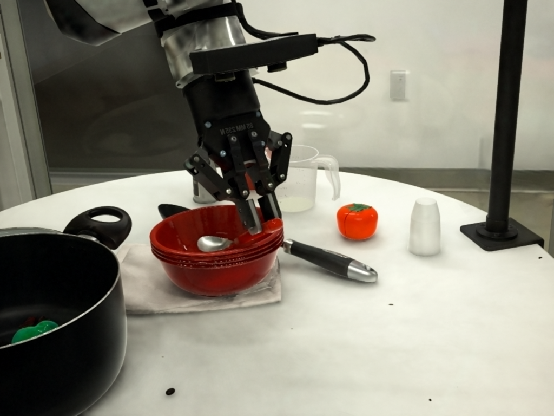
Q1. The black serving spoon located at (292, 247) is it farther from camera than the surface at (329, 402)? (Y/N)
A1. Y.

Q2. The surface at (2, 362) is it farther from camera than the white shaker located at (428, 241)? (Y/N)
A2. N.

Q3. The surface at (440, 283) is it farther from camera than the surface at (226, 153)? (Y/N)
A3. Y.

